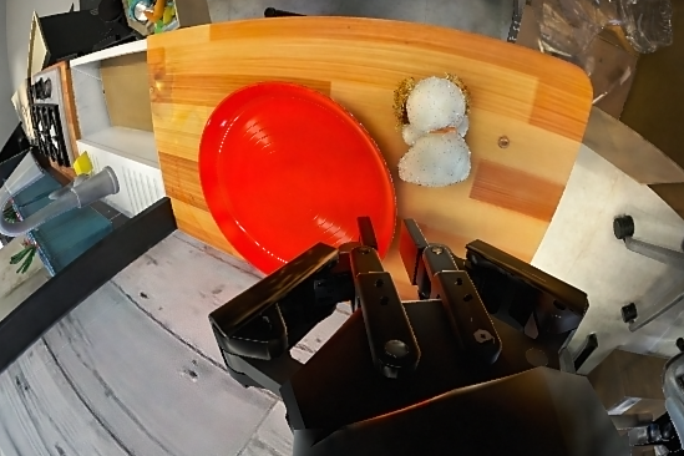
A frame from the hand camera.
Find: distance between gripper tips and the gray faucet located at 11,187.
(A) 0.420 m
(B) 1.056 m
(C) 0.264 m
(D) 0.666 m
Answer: A
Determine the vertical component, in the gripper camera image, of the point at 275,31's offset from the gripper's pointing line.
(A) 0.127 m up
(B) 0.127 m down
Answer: A
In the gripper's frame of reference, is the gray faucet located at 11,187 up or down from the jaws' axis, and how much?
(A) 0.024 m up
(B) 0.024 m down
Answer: A
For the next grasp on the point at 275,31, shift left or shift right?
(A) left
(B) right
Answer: A
